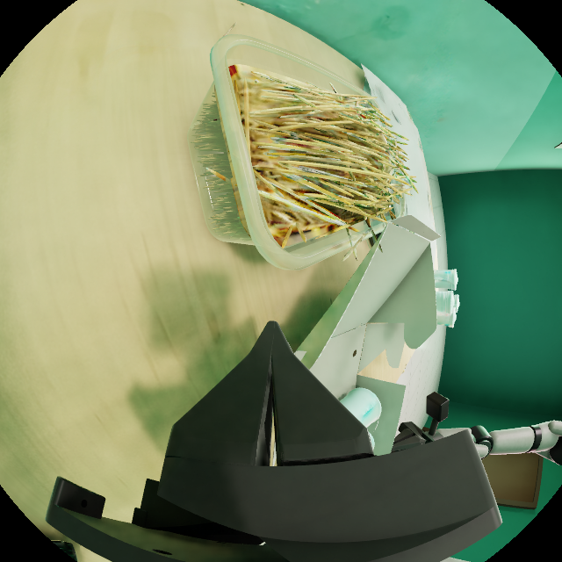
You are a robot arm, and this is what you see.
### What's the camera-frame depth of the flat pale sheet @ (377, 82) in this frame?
30.5 centimeters.

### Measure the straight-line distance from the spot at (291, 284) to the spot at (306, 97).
13.9 centimeters.

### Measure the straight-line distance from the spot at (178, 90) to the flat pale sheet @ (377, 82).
38.7 centimeters.

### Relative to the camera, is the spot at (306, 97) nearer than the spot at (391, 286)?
Yep.

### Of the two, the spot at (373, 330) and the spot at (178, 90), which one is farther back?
The spot at (373, 330).

